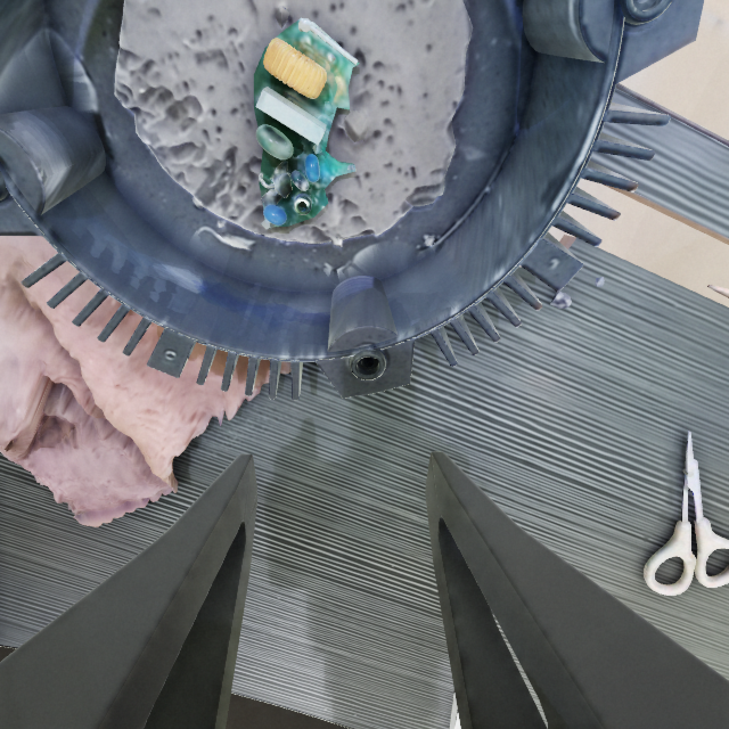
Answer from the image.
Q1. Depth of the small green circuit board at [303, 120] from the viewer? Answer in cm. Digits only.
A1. 12.6

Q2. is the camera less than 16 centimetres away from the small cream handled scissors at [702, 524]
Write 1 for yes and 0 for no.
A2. 0

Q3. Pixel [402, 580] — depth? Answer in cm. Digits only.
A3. 24.6

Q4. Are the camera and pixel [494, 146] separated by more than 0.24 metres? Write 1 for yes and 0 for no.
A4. 0

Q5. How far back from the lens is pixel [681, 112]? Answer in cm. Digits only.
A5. 38.3

